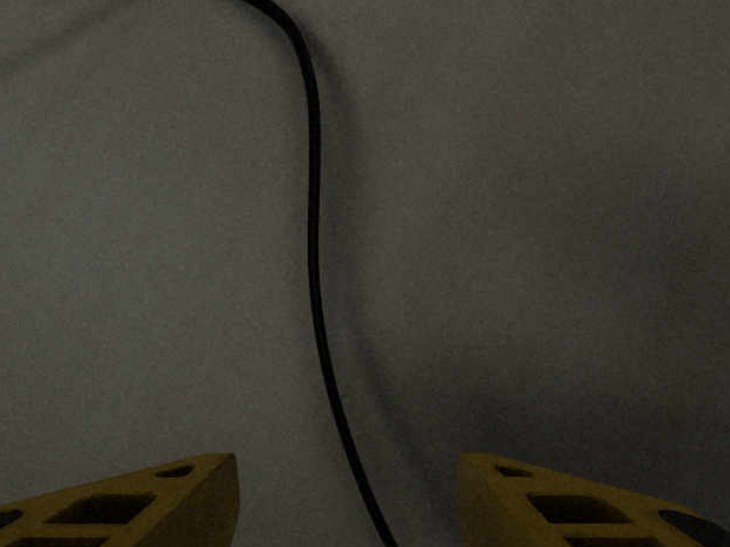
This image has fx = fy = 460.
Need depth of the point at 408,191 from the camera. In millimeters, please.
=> Maybe 160 mm.
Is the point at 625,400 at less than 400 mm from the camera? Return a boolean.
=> true
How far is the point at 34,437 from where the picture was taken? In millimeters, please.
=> The depth is 164 mm.
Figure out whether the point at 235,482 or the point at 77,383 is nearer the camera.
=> The point at 235,482 is in front.
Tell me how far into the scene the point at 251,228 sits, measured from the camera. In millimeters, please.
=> Approximately 162 mm.
